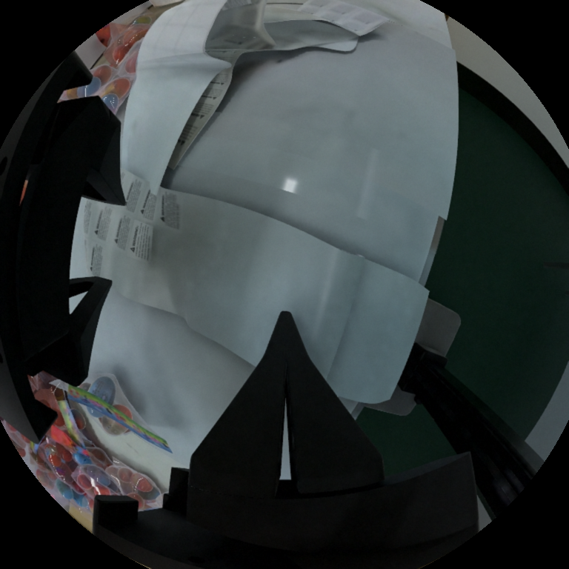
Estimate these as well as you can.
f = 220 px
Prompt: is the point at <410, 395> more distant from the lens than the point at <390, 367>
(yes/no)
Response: yes

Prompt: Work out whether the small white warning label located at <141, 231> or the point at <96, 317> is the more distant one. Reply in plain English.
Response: Out of the small white warning label located at <141, 231> and the point at <96, 317>, the one further from the camera is the small white warning label located at <141, 231>.

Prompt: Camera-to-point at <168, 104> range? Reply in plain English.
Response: From where the picture was taken, the point at <168, 104> is about 4.7 inches away.

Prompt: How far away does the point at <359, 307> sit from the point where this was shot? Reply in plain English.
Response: From the lens, the point at <359, 307> is about 4.8 inches away.

